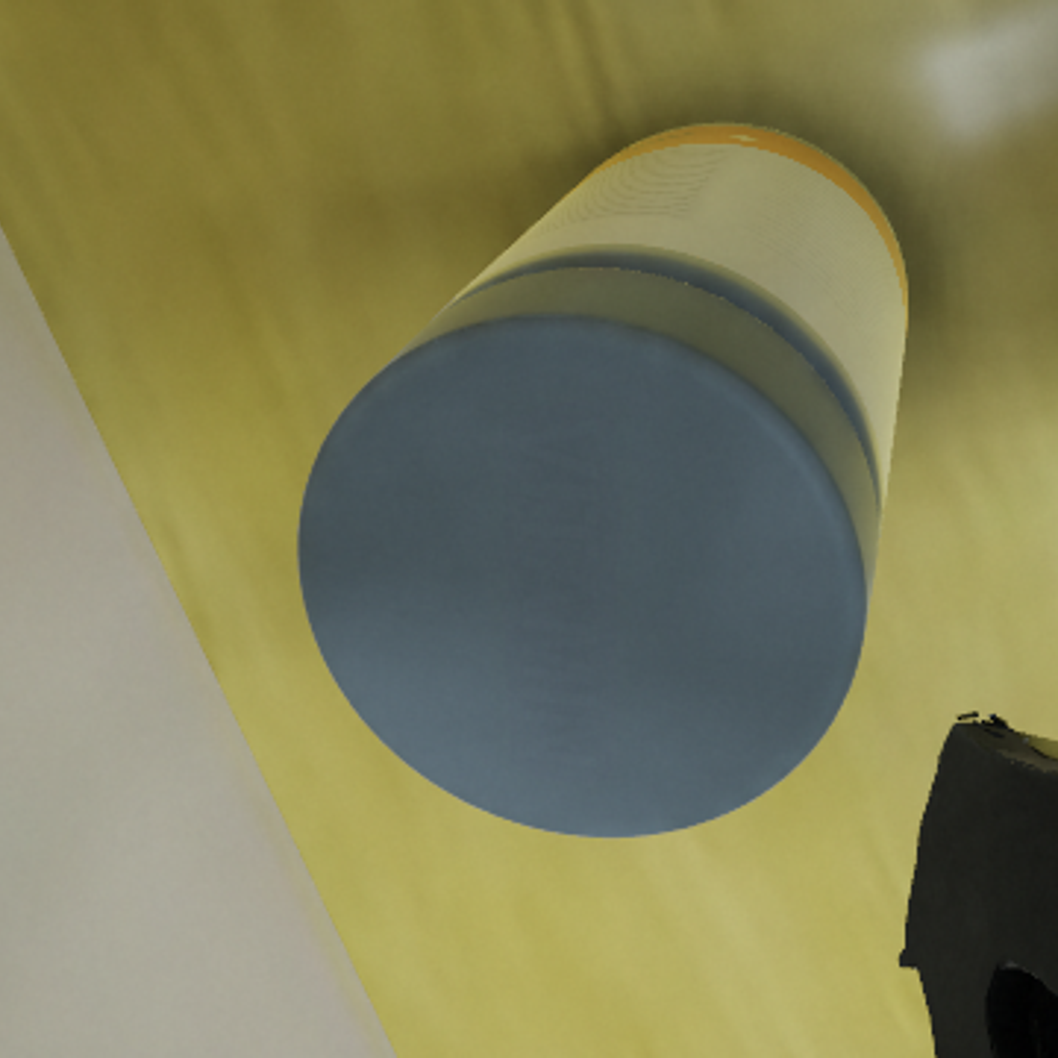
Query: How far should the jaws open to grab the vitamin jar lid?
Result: 0.049 meters
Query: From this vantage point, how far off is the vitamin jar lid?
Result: 0.125 meters
